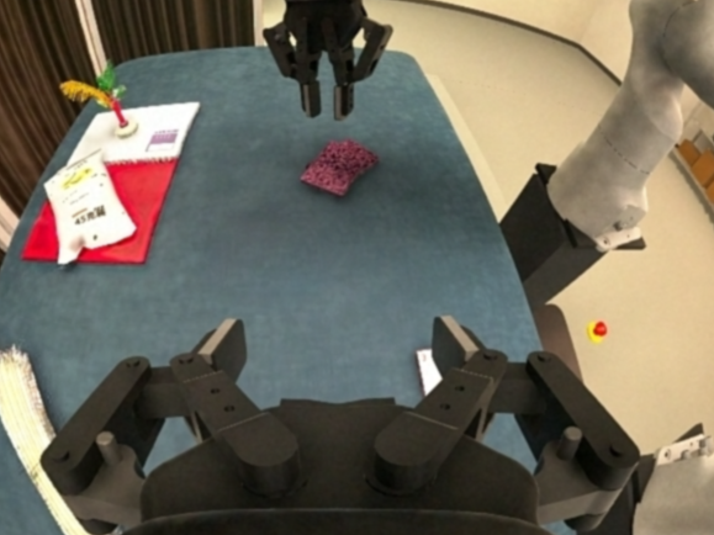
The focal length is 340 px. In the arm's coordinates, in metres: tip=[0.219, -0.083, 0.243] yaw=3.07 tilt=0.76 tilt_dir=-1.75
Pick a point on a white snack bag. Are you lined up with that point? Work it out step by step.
White snack bag: pixel (84, 207)
Going straight down, the gripper lands at: (323, 389)
Gap right in the picture ≈ -0.315 m
Gap up in the picture ≈ 0.187 m
Picture right, in the arm's axes = (cos(yaw), sin(yaw)) = (cos(3.07), sin(3.07)) = (-0.997, 0.072)
Picture up, in the arm's axes = (-sin(yaw), cos(yaw)) = (-0.072, -0.997)
Move = gap right × picture right + gap up × picture up = -0.315 × (-0.997, 0.072) + 0.187 × (-0.072, -0.997) = (0.301, -0.209) m
Target = tip + move = (0.219, -0.083) + (0.301, -0.209) = (0.520, -0.292) m
Length of the move = √(0.301² + (-0.209)²) = 0.366 m
Lined up (within 0.02 m)? 0.366 ≥ 0.02, so no
